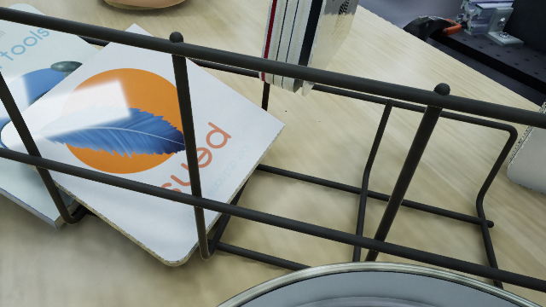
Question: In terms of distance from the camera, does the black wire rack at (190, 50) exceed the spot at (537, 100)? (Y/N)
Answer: N

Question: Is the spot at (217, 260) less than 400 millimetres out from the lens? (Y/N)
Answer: Y

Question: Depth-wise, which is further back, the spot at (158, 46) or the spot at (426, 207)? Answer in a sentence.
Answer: The spot at (426, 207), it's more distant.

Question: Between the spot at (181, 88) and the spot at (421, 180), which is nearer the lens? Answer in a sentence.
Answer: The spot at (181, 88) is closer to the camera.

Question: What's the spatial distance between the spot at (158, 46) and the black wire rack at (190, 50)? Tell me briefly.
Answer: approx 9 millimetres

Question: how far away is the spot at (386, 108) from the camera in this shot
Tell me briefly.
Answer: Around 199 millimetres.

